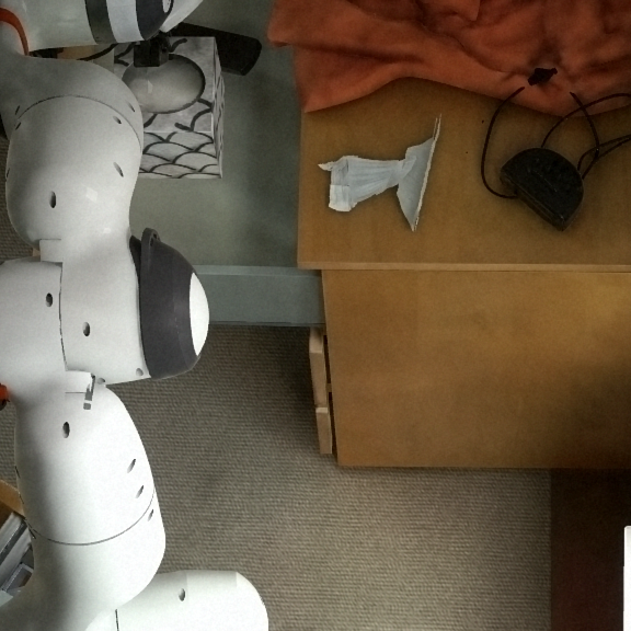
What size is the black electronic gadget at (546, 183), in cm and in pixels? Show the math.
Real size: about 9.8 cm
Opposite edges: (514, 155), (579, 211)
Apparent size = sqrt((579 - 514)^2 + (211 - 155)^2) = 86 px
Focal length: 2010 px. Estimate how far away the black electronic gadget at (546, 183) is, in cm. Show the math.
Depth = focal length * real size / apparent size = 2010 * 9.8 / 86 = 229.0 cm
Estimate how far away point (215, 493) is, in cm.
297.2
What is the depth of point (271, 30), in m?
2.392
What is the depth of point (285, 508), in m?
2.967
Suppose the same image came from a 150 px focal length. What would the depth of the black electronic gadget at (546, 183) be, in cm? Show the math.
Depth = focal length * real size / apparent size = 150 * 9.8 / 86 = 17.1 cm
